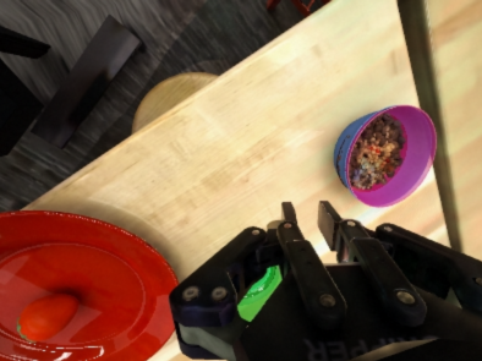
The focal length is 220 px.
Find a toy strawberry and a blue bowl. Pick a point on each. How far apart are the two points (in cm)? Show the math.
Toy strawberry: at (39, 315), depth ≈ 22.8 cm
Blue bowl: at (351, 131), depth ≈ 25.2 cm
Difference across the image ≈ 38.9 cm
Depth difference = 25.2 - 22.8 = 2.4 cm
Straight-line distance = √(difference across the image² + depth difference²) = √(38.9² + 2.4²) = 39.0 cm
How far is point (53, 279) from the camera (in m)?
0.25
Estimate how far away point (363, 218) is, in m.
0.35
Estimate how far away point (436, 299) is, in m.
0.08
